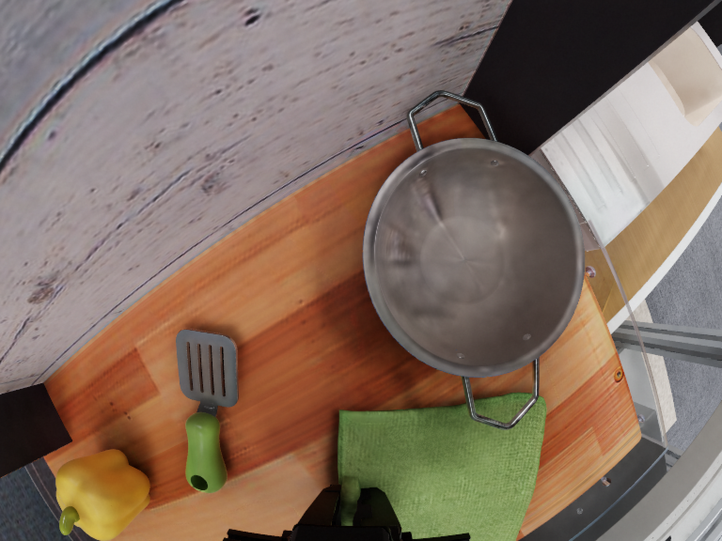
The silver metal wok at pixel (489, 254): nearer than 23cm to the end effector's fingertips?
yes

